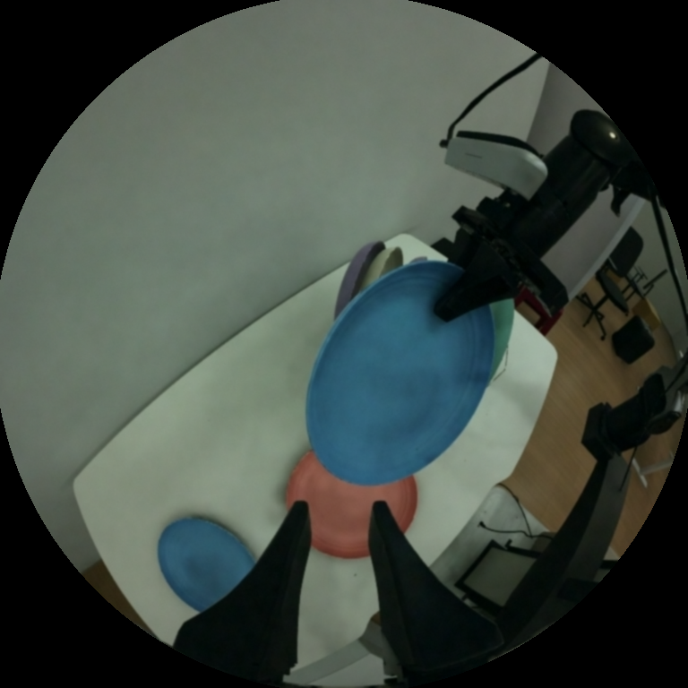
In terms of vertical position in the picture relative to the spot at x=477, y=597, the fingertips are further up.
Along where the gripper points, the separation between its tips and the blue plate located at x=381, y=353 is 112mm.
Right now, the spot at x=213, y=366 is 434mm from the gripper tips.
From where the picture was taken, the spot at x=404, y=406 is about 212mm away.
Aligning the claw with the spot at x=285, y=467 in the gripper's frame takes 94mm to the left and 191mm down.
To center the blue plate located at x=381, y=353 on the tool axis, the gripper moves 30mm to the right and 36mm up.
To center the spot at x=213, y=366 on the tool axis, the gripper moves 259mm to the left and 63mm down.
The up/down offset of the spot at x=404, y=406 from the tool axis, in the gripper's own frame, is 19mm down.
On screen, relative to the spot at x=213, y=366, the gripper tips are lower.
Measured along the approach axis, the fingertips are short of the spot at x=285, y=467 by 224mm.
